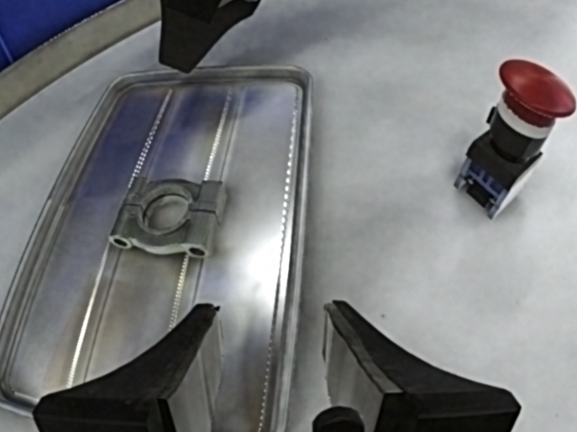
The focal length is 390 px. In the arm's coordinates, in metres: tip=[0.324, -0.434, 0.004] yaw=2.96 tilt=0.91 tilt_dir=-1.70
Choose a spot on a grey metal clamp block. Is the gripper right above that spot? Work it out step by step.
Grey metal clamp block: at (196, 227)
Spot straight below the gripper: (276, 356)
Error right in the image ~ -0.035 m
Error up in the image ~ 0.056 m
Image right, in the arm's axes = (cos(yaw), sin(yaw)) = (cos(2.96), sin(2.96)) = (-0.984, 0.181)
Image up, in the arm's axes = (-sin(yaw), cos(yaw)) = (-0.181, -0.984)
Move = error right * image right + error up * image up = -0.035 * (-0.984, 0.181) + 0.056 * (-0.181, -0.984) = (0.024, -0.061) m
Goal = tip + move = (0.324, -0.434) + (0.024, -0.061) = (0.348, -0.495) m
Length of the move = sqrt(0.024**2 + (-0.061)**2) = 0.066 m
Lined up (within 0.02 m)? 0.066 >= 0.02, so no
